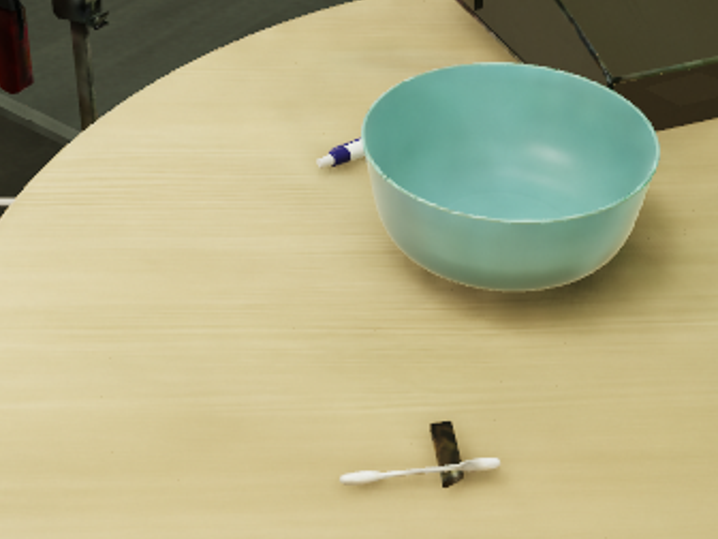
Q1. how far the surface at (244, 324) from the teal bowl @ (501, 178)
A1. 0.207 m.

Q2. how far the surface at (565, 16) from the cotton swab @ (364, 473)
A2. 0.391 m.

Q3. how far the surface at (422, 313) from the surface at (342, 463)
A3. 0.133 m.

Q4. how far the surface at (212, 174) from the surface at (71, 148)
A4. 0.093 m.

